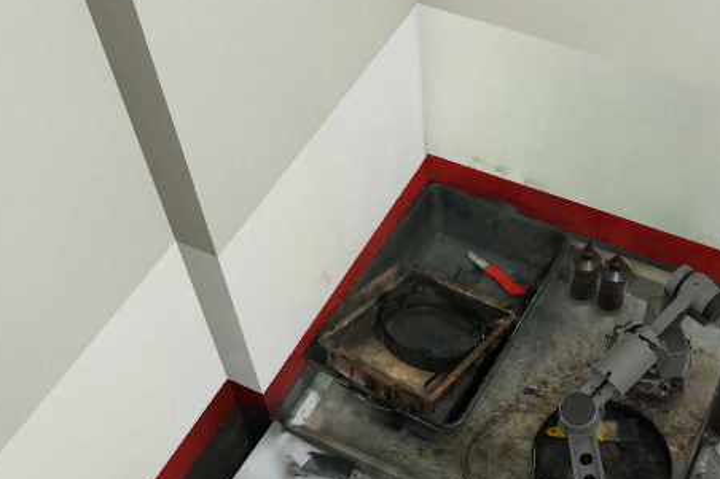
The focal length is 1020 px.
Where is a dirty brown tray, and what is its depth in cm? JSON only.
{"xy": [397, 382], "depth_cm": 195.5}
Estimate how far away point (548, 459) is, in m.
2.05
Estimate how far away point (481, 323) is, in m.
2.22
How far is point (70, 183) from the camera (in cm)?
139.7
